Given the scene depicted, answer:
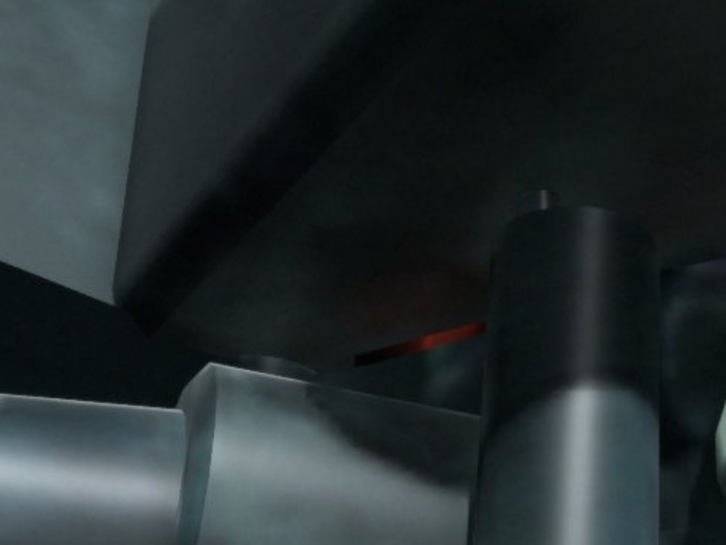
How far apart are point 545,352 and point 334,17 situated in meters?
0.033

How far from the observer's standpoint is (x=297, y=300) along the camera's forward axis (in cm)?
14.7

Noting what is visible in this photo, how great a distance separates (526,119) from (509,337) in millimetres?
19

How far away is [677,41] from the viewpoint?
106 millimetres

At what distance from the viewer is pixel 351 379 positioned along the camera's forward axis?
14.5 cm

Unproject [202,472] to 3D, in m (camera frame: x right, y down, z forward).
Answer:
(-0.013, 0.016, 0.109)

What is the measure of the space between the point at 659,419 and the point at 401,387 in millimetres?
32

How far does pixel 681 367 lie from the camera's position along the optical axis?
119mm

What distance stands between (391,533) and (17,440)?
1.27 inches

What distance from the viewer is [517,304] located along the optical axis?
0.115 meters

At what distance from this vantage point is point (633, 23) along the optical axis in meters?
0.105

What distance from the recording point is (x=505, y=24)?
4.15 inches

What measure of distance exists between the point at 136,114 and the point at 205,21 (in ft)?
0.075

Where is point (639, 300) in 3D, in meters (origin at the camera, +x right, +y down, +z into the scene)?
(0.024, 0.002, 0.114)

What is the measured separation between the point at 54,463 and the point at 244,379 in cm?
1.8

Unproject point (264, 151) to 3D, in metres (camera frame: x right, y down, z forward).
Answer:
(-0.009, -0.011, 0.128)

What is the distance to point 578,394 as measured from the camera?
0.108 m

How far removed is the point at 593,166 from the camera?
0.122 m
